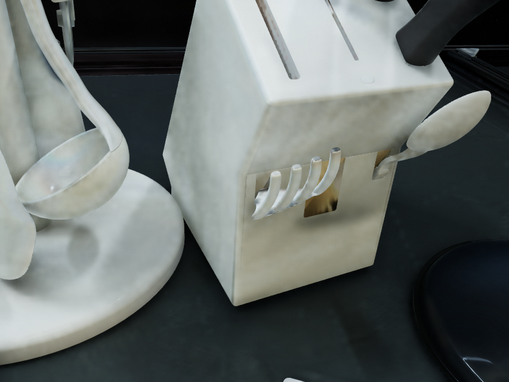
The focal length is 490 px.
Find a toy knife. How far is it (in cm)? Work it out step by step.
Location: (413, 43)
Opposite edges: (426, 2), (455, 33)
Span in the image = sqrt((455 - 426)^2 + (33 - 2)^2) = 42 px
Actual span: about 1.4 cm
Distance from the camera = focal length * actual span / span in the image = 490 * 1.4 / 42 = 16.3 cm
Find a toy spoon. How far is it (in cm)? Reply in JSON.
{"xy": [462, 112], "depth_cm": 15.9}
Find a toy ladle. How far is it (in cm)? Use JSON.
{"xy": [56, 192], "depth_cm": 17.5}
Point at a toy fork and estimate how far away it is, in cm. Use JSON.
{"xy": [264, 206], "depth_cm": 13.4}
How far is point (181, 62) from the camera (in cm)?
45.6
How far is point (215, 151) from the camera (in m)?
0.19
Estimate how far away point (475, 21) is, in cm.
55.0
